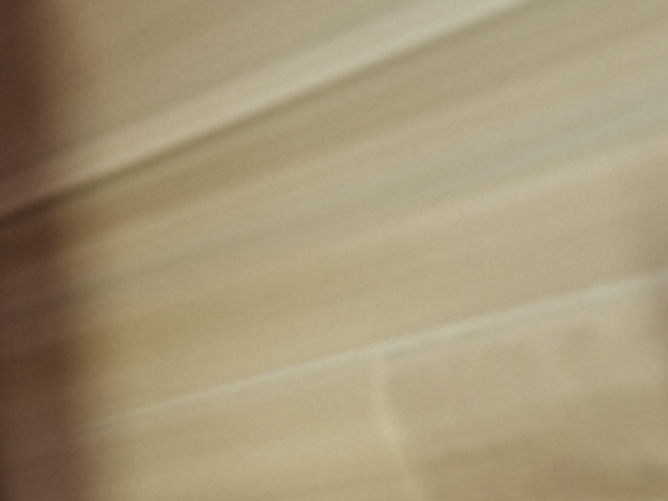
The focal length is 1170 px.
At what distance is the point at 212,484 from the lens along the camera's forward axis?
28.5cm

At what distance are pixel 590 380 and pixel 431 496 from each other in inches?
1.86

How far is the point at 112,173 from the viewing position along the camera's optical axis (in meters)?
0.276

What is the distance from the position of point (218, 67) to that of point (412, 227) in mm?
56

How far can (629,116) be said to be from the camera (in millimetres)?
214

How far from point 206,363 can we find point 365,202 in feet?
0.199

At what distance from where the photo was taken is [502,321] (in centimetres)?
23.7

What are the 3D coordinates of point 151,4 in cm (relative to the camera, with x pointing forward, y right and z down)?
(25.9, -4.0, -5.4)

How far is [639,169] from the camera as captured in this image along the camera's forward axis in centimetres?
21.6

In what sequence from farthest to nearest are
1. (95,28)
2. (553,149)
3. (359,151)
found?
(95,28)
(359,151)
(553,149)

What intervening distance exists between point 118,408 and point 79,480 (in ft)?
0.091

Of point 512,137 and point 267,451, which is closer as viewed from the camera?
point 512,137

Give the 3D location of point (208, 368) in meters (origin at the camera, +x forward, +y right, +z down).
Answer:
(0.276, -0.030, 0.028)

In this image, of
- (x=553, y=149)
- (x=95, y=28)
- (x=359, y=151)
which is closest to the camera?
(x=553, y=149)

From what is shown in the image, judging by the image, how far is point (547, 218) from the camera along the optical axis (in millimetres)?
227

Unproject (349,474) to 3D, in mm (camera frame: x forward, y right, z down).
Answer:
(264, 4, 51)

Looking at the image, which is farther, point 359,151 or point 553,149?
point 359,151

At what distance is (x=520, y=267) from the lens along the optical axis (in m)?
0.232

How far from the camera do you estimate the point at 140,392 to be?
28.9 centimetres

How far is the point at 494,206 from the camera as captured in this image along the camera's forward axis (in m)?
0.231

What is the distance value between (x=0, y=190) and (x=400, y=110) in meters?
0.114

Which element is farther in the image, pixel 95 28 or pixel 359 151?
pixel 95 28

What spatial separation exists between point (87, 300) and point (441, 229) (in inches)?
3.90
